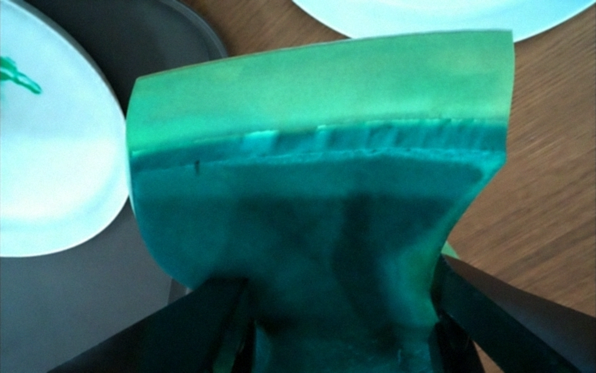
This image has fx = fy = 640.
[request] Between the green sponge at (411, 118) and point (561, 370), what's closest to the camera?
[reply] point (561, 370)
[request] How far is the green sponge at (411, 118) from point (561, 370)?
[reply] 45 mm
[request] Which one's nearer, point (360, 30) or point (226, 154)?
[reply] point (226, 154)
